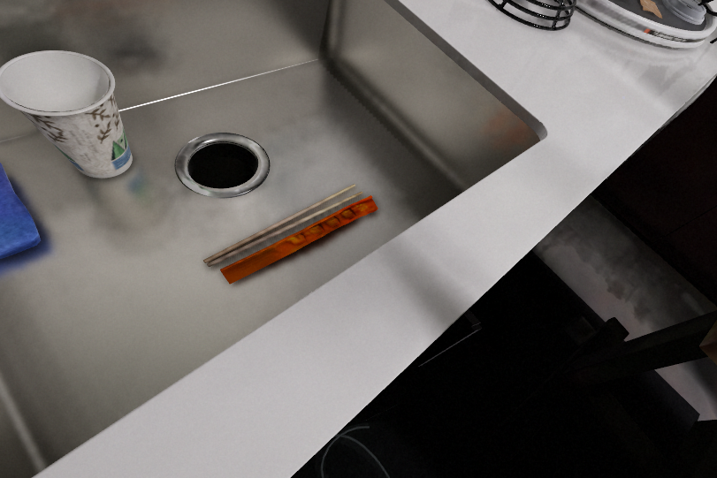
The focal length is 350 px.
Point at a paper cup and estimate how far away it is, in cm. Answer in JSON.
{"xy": [70, 102], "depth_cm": 39.2}
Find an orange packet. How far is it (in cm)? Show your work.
Position in the image: (337, 221)
Endpoints: (224, 276), (373, 202)
Size in the image = √((373 - 224)² + (276 - 202)²) = 166 px
Physical size ≈ 21.3 cm
Distance from the camera = focal length · physical size / size in the image = 350 · 21.3 / 166 = 44.9 cm
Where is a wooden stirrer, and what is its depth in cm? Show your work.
Position in the image: (281, 230)
Endpoints: (207, 265), (362, 192)
Size in the image = √((362 - 207)² + (265 - 192)²) = 171 px
Physical size ≈ 22.0 cm
Distance from the camera = focal length · physical size / size in the image = 350 · 22.0 / 171 = 45.0 cm
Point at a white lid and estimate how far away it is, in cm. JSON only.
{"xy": [678, 4], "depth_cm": 69.7}
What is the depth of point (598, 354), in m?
0.967
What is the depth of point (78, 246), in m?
0.375
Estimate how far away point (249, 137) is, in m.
0.514
